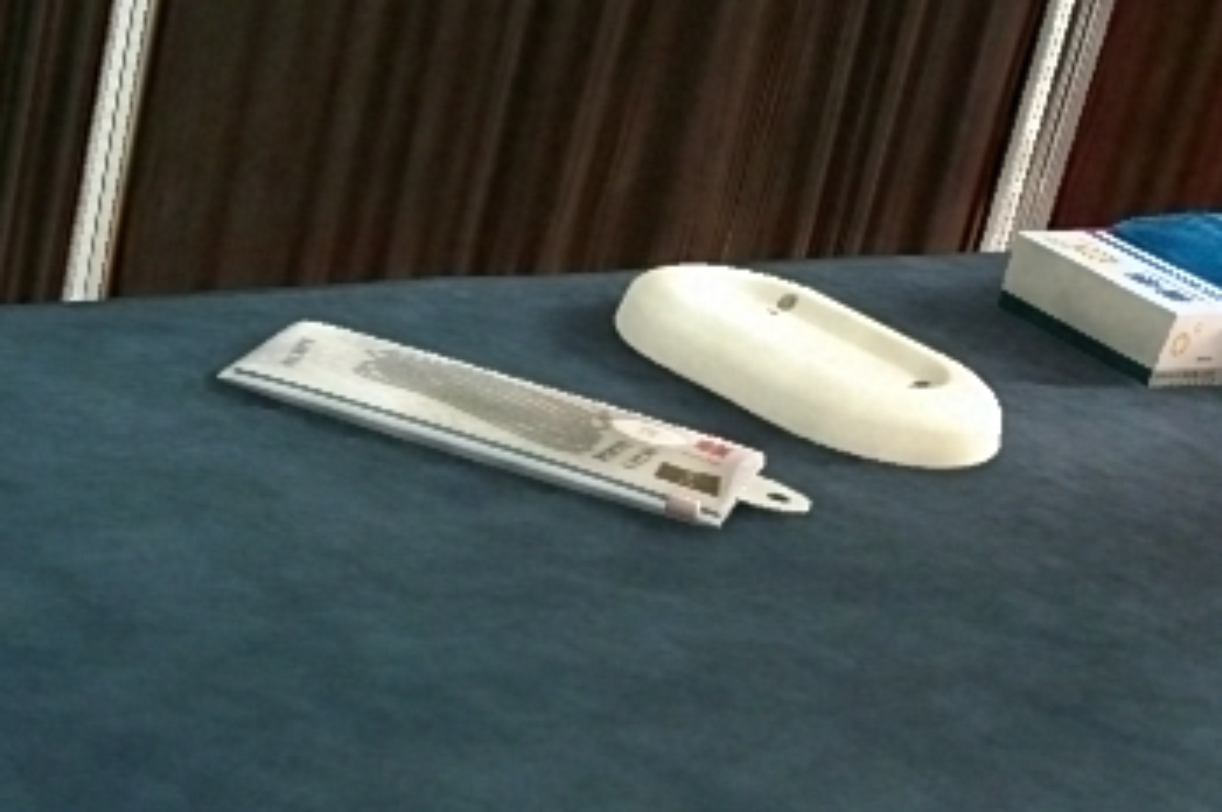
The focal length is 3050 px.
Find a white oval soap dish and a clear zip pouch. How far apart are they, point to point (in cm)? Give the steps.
White oval soap dish: pixel (870, 400), depth ≈ 114.1 cm
Clear zip pouch: pixel (498, 414), depth ≈ 105.6 cm
Offset in the image plane ≈ 12.6 cm
Depth offset = 114.1 − 105.6 = 8.5 cm
Straight-line distance = √(offset in the image plane² + depth offset²) = √(12.6² + 8.5²) = 15.2 cm
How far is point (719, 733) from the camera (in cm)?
88.2
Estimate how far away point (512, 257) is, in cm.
142.1
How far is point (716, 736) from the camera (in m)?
0.879
